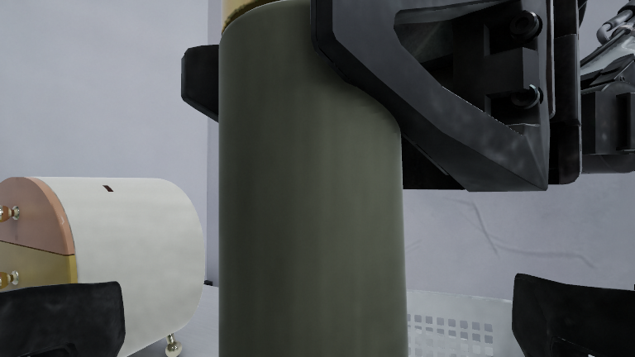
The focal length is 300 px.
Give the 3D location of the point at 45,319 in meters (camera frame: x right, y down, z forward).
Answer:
(-0.045, 0.023, 0.049)

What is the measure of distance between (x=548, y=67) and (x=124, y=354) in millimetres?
472

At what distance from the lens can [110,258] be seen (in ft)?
1.032

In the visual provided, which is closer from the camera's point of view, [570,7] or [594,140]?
[570,7]

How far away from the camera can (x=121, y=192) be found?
14.50 inches

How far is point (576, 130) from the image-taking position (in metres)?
0.093

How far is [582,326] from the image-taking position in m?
0.047

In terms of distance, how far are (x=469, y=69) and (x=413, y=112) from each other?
1.62 inches

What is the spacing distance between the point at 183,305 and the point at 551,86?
1.462 ft

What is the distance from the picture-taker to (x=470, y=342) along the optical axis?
356mm

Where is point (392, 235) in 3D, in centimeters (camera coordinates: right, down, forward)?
(1.5, 1.2, 6.1)

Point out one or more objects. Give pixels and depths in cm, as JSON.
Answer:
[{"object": "white plastic basket", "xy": [507, 341], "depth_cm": 34.5}]

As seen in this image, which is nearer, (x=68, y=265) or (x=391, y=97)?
(x=391, y=97)

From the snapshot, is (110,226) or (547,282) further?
(110,226)

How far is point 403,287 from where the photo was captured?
0.213 ft

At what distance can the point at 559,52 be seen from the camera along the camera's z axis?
90mm

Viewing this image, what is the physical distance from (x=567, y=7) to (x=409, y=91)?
8.0cm

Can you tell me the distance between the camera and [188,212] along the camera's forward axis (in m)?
0.421
